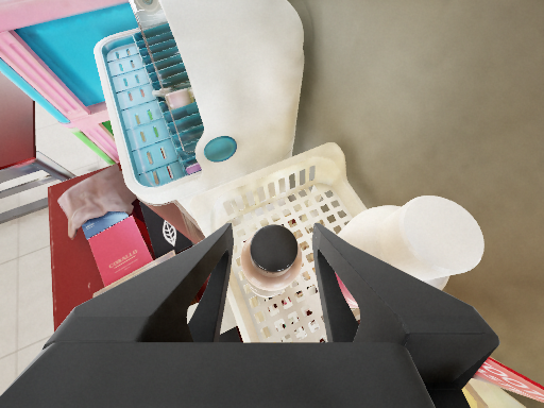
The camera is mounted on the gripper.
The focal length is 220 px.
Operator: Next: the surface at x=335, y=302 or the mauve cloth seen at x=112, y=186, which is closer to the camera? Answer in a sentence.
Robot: Of the surface at x=335, y=302 and the mauve cloth seen at x=112, y=186, the shallower in depth is the surface at x=335, y=302.
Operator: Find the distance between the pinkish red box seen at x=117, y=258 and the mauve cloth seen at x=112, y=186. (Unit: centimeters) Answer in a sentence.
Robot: The actual distance between the pinkish red box seen at x=117, y=258 and the mauve cloth seen at x=112, y=186 is close to 19.3 centimetres.
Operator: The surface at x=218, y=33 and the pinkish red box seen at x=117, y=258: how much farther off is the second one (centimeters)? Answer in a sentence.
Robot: The camera's distance to the pinkish red box seen at x=117, y=258 is greater than its distance to the surface at x=218, y=33 by 32.4 centimetres.
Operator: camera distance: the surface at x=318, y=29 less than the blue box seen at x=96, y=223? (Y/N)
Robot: Y
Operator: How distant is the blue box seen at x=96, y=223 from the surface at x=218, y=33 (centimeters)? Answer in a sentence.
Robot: The straight-line distance between the surface at x=218, y=33 and the blue box seen at x=96, y=223 is 55.1 centimetres.
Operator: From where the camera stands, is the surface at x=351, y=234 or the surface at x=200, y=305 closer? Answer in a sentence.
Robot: From the camera's viewpoint, the closer of the surface at x=351, y=234 and the surface at x=200, y=305 is the surface at x=200, y=305.
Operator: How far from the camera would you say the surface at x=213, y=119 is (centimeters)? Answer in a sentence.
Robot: The camera is separated from the surface at x=213, y=119 by 22.1 centimetres.
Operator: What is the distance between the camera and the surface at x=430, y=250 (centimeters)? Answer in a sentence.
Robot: The surface at x=430, y=250 has a depth from the camera of 8.6 centimetres.
